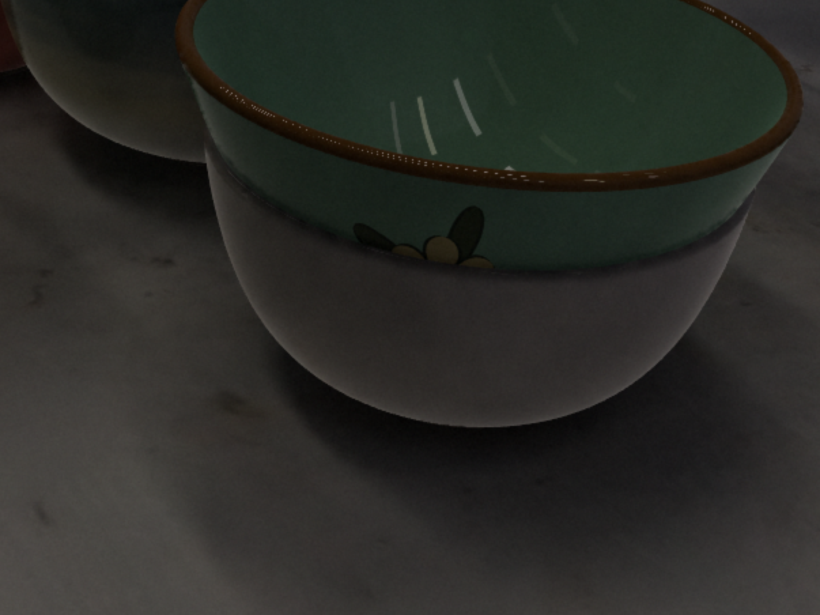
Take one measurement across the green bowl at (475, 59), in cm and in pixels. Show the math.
Real span ≈ 10.3 cm
Edges: (183, 70), (784, 145)
Span in the image = √((784 − 183)² + (145 − 70)²) = 606 px
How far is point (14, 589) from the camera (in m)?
0.20
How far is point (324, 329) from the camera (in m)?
0.22
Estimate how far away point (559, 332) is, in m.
0.21
